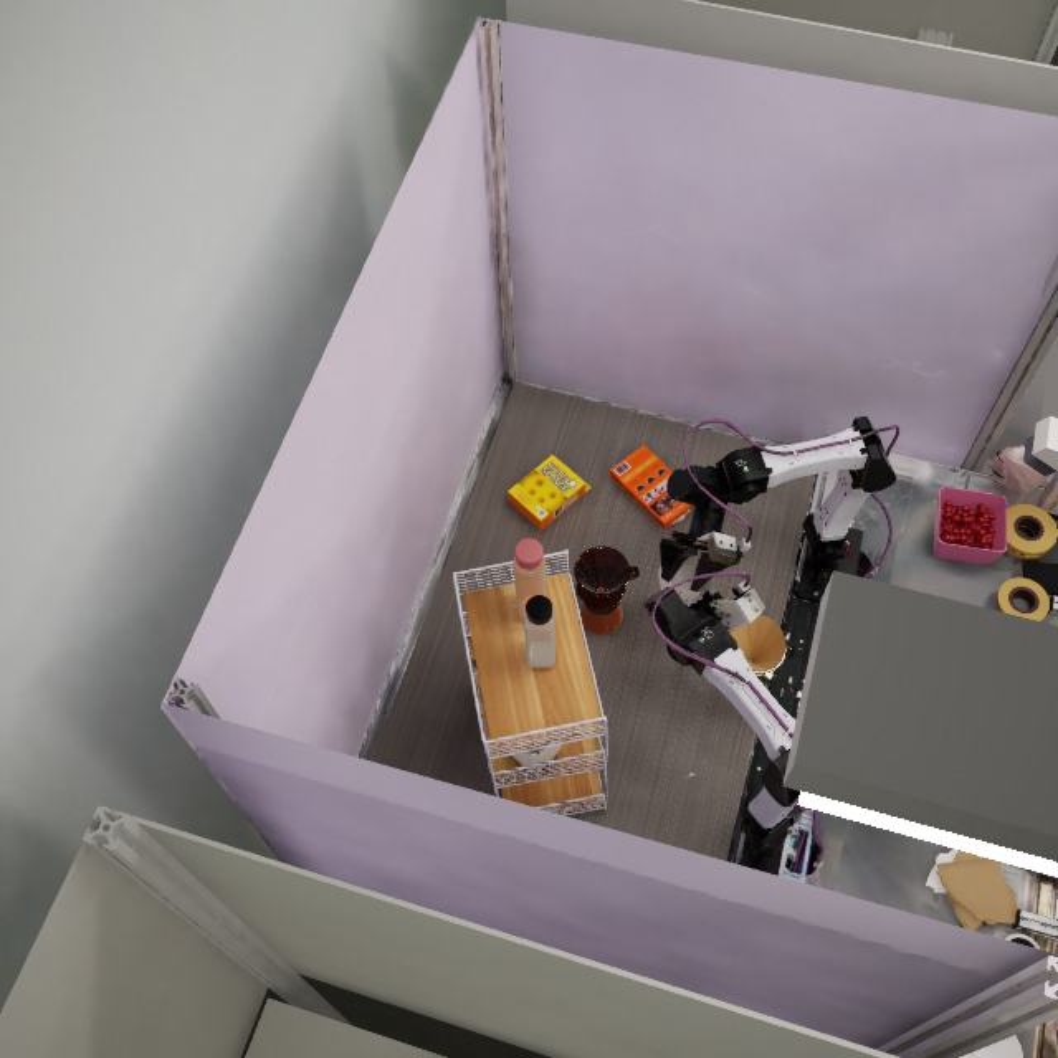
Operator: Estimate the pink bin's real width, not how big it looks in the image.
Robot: About 0.15 m
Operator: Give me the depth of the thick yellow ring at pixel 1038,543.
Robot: About 2.54 m
